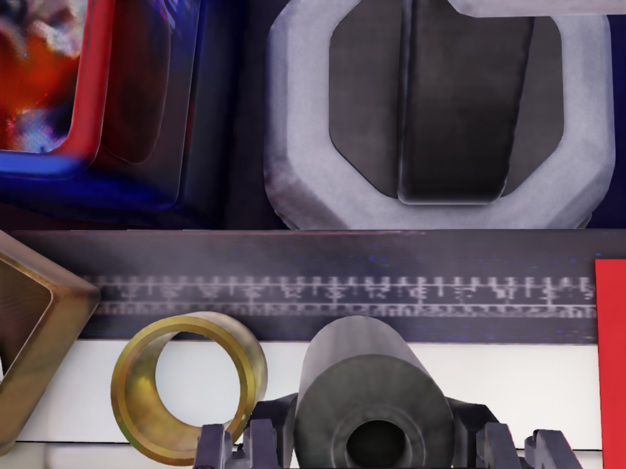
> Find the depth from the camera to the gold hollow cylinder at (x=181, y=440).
297 mm.
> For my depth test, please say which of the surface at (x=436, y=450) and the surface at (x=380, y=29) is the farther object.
The surface at (x=380, y=29).
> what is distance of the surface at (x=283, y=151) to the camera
759 mm.
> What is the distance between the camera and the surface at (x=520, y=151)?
719 mm.
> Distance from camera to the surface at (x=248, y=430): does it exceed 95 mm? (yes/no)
Yes.
